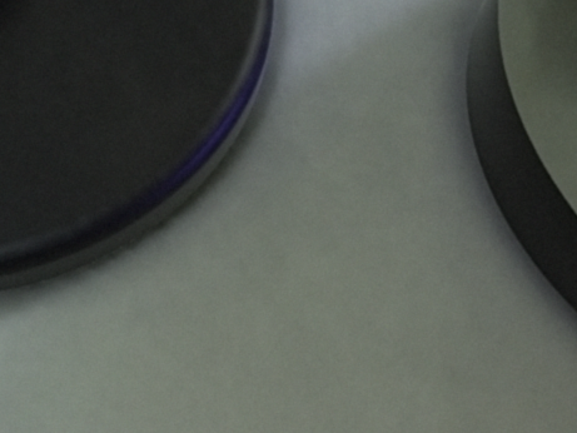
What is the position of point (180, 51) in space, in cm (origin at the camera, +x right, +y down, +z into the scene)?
(-2.5, -3.9, 17.0)

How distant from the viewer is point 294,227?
0.175 metres

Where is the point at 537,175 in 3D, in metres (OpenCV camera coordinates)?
(0.050, -0.009, 0.162)

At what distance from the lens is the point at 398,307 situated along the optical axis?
17.2 centimetres

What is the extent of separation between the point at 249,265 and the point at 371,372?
3.5 cm

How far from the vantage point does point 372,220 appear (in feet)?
0.588

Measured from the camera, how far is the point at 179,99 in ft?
0.540

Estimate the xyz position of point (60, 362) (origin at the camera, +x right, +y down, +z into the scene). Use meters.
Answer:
(-0.049, 0.032, 0.154)

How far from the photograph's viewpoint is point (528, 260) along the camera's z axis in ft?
0.596

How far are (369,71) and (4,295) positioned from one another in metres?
0.108

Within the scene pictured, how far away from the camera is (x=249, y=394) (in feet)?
0.521

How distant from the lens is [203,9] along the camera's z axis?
175mm

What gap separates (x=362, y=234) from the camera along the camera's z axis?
178 mm

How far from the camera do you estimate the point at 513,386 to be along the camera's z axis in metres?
0.169
